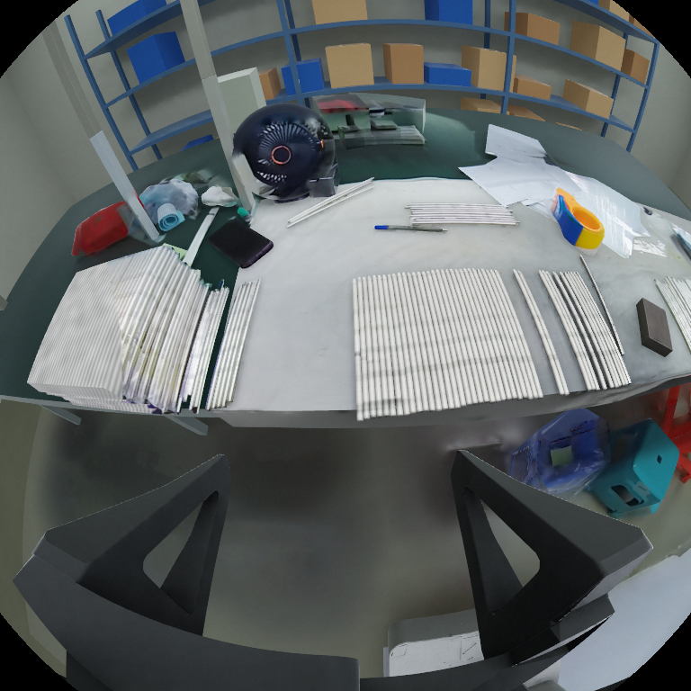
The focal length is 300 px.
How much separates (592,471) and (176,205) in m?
1.46

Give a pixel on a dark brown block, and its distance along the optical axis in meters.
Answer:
[660, 342], 0.316 meters

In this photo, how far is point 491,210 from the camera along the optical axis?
1.747 ft

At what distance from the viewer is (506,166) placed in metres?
0.64

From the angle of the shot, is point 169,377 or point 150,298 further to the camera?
point 169,377

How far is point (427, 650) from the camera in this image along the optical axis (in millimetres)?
463

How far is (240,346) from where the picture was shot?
42.6 centimetres

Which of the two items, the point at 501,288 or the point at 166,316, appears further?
the point at 501,288

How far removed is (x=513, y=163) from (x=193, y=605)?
3.198 ft

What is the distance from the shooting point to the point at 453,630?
0.51 meters

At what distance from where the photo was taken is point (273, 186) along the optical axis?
0.56 metres

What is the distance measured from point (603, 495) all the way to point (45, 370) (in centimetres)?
156.0

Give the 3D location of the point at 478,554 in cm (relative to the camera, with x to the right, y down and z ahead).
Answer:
(4.4, 7.0, 7.6)

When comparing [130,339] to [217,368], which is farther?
[217,368]

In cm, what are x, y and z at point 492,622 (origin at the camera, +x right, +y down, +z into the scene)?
(4.5, 8.5, 5.6)

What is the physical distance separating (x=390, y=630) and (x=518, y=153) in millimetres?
1479

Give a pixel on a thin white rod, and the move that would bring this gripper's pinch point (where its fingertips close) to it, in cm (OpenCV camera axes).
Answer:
(375, 355), offset (4.1, -3.4, 28.5)

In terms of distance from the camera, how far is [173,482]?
75 mm

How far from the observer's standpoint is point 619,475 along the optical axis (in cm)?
63.1
